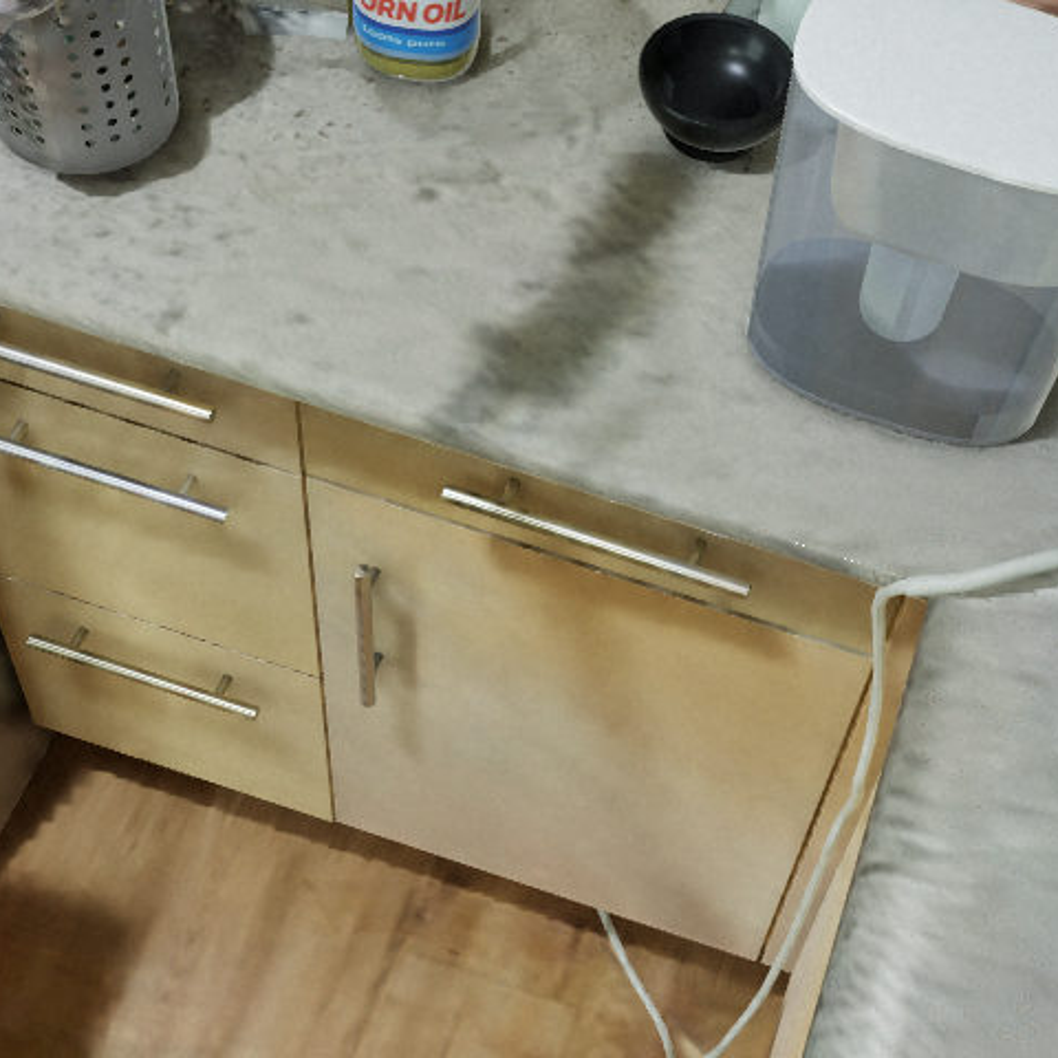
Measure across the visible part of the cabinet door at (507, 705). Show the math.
Actual size ~ 41.0 cm
Opposite edges: (319, 643), (816, 808)
Apparent size = sqrt((816 - 319)**2 + (808 - 643)**2) = 524 px
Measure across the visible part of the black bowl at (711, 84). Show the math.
Actual size ~ 10.2 cm
Opposite edges: (699, 160), (724, 13)
Apparent size = sqrt((724 - 699)**2 + (160 - 13)**2) = 149 px
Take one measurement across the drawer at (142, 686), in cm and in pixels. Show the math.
Actual size ~ 30.0 cm
Opposite edges: (4, 641), (330, 748)
Apparent size = sqrt((330 - 4)**2 + (748 - 641)**2) = 343 px
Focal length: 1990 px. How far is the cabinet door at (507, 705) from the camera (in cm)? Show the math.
Depth = focal length * actual size / apparent size = 1990 * 41.0 / 524 = 155.7 cm
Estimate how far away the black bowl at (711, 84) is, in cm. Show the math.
Depth = focal length * actual size / apparent size = 1990 * 10.2 / 149 = 136.2 cm
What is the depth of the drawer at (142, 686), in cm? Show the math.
Depth = focal length * actual size / apparent size = 1990 * 30.0 / 343 = 174.1 cm
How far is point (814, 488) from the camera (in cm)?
122.3
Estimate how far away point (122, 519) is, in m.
1.489
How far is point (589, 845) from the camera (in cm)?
172.9
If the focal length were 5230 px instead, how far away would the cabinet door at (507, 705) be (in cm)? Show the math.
Depth = focal length * actual size / apparent size = 5230 * 41.0 / 524 = 409.2 cm
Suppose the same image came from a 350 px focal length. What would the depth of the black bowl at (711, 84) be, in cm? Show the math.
Depth = focal length * actual size / apparent size = 350 * 10.2 / 149 = 24.0 cm
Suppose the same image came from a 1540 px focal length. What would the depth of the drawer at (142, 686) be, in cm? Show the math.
Depth = focal length * actual size / apparent size = 1540 * 30.0 / 343 = 134.7 cm
